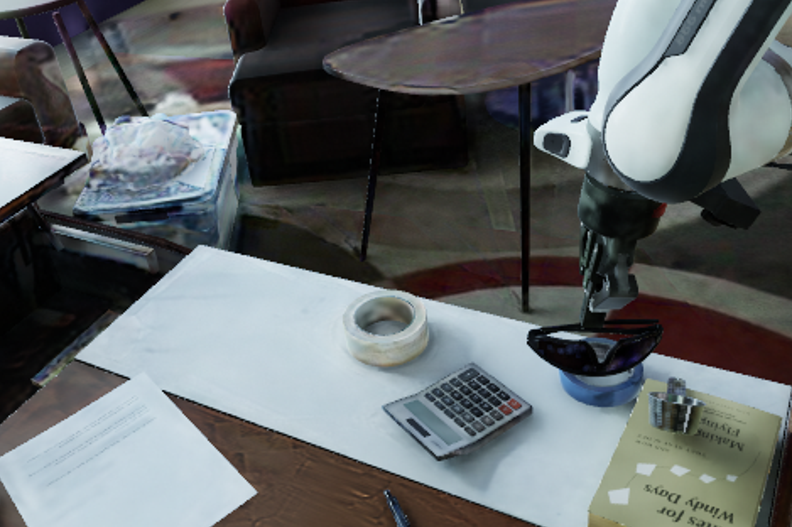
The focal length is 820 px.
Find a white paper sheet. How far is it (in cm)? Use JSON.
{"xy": [130, 446], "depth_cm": 100.3}
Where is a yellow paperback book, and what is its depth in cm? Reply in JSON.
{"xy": [661, 509], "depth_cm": 78.6}
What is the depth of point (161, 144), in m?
1.918
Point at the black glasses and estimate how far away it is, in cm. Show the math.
Position in the image: (566, 360)
Edges: (530, 347), (654, 347)
Size in pixels = 654 - 530 = 124 px
True size ≈ 12.5 cm
Depth = focal length × true size / size in pixels = 820 × 12.5 / 124 = 82.7 cm
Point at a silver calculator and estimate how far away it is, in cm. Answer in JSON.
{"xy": [478, 409], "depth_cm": 95.3}
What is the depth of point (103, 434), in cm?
102.7
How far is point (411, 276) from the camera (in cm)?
188.4
